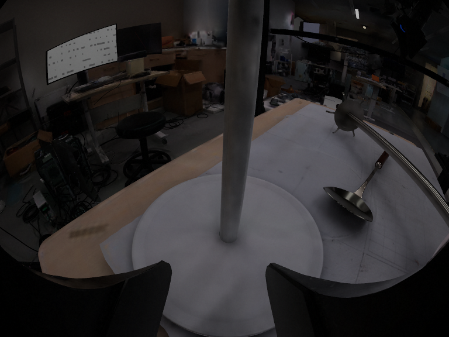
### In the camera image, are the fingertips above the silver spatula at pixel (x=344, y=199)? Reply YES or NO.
NO

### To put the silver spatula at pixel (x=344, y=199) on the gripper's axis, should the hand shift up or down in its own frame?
down

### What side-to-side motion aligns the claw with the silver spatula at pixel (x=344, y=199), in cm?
right: 18 centimetres

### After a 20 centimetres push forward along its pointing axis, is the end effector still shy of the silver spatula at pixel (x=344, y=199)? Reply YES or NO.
NO

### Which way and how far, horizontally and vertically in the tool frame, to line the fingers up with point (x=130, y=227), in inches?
left: 4 inches, then down: 2 inches

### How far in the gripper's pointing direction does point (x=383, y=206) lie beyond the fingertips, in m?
~0.11 metres

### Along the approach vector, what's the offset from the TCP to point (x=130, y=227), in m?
~0.08 metres

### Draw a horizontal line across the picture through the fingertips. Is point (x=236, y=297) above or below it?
below

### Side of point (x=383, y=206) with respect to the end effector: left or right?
right

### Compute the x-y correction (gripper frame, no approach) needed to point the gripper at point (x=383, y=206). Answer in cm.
right: 26 centimetres, then down: 5 centimetres

